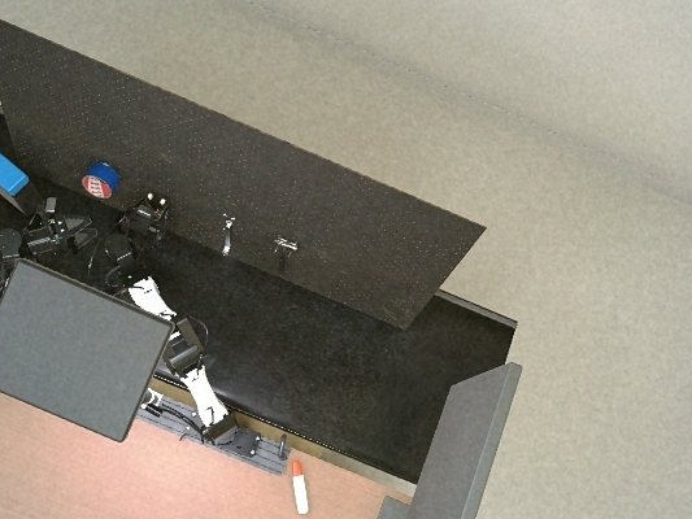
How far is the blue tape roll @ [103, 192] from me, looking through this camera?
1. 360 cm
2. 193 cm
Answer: 2.
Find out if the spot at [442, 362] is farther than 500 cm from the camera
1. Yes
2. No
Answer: 2.
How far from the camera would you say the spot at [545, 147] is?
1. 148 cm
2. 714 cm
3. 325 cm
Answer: 3.
